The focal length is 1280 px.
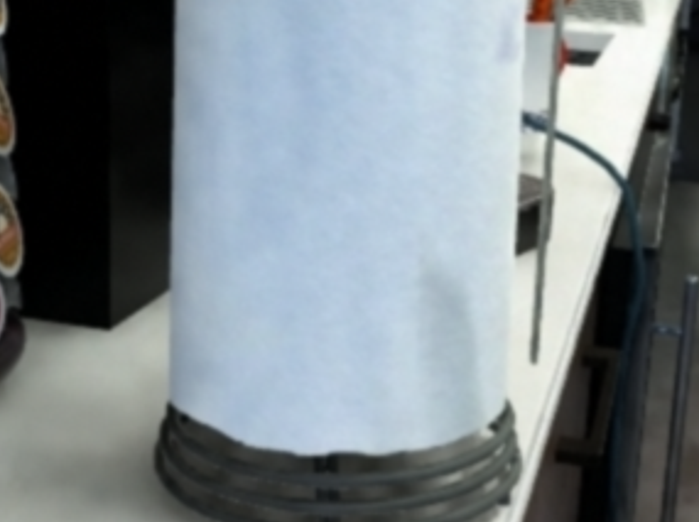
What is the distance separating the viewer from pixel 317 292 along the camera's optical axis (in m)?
0.495

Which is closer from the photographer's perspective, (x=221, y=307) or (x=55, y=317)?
(x=221, y=307)

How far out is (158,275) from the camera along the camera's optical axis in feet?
2.675

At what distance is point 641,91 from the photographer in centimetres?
175.4

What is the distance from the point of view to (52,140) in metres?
0.737

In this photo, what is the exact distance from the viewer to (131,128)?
752 millimetres

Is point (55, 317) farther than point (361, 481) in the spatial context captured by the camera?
Yes

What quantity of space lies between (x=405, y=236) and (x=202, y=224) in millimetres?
83

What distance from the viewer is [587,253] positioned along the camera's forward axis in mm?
963

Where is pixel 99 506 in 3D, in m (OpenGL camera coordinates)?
(-0.106, -0.104, -0.558)

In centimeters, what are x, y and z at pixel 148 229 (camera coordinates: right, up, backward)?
(-12.3, 2.0, -79.2)

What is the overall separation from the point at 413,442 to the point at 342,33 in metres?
0.166

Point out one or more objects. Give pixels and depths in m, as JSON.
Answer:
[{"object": "paper towel roll", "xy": [283, 241], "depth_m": 0.493}, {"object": "paper towel holder", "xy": [170, 425], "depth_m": 0.561}]

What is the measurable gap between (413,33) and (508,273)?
122 mm

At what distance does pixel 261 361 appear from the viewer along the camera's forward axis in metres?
0.509

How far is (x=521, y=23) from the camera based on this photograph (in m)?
0.519

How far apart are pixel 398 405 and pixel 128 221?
30.6 cm
